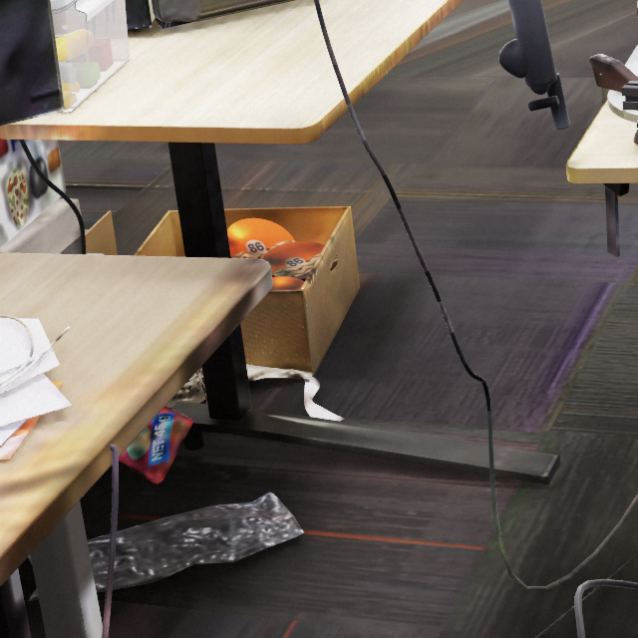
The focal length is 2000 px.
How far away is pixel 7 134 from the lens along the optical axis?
2.271 meters

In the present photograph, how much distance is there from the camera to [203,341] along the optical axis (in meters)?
2.037

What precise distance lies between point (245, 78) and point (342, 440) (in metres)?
1.059

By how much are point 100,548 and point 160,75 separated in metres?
0.971

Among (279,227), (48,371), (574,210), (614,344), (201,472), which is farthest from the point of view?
(574,210)

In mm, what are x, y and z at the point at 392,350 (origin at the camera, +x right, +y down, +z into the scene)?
(134, 58, 3668)

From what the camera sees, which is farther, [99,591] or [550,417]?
[550,417]

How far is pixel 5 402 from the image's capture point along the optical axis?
1.922m

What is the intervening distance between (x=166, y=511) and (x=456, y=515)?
18.51 inches

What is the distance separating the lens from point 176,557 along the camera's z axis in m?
3.039

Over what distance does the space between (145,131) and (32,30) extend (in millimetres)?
164

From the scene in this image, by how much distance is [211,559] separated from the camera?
3020mm

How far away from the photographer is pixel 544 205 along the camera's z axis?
13.871 ft

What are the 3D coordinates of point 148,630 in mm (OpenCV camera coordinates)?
(-247, 450, 2890)

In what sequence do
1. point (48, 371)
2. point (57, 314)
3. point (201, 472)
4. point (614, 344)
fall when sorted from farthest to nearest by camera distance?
point (614, 344) → point (201, 472) → point (57, 314) → point (48, 371)

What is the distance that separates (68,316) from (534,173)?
2.415 meters

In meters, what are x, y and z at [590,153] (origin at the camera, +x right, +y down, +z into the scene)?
(0.285, -0.174, 2.100)

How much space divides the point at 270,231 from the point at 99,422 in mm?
2010

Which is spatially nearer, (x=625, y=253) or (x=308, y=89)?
(x=308, y=89)

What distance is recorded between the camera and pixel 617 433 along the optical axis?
328.2cm

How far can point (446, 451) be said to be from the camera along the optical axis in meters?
3.214

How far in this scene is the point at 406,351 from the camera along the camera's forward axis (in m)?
3.658

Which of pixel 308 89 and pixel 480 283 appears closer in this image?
pixel 308 89
